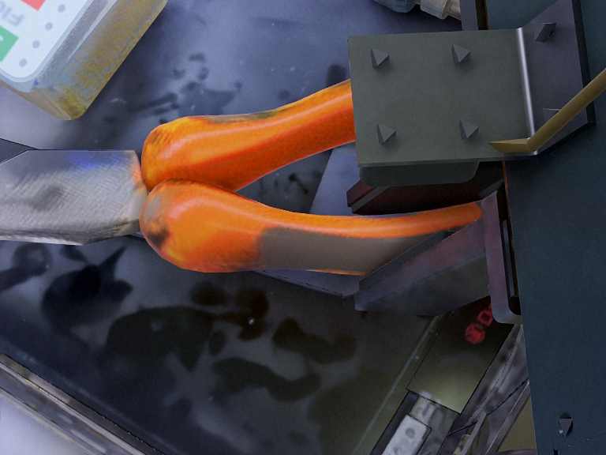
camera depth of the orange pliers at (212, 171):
39 cm
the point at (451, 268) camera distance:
35 cm
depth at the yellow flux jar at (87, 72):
43 cm
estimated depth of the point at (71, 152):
40 cm
